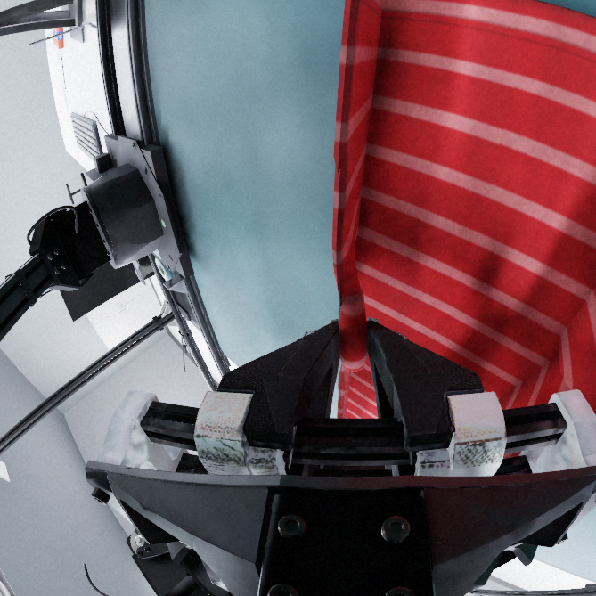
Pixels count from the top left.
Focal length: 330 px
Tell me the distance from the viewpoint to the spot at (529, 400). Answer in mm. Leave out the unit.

131

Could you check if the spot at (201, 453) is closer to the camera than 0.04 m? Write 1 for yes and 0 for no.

0

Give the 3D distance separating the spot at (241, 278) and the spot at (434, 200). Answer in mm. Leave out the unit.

262

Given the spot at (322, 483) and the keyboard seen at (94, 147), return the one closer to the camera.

spot at (322, 483)

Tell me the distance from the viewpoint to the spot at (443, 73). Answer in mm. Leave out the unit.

105

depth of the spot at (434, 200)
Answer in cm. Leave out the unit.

14.5

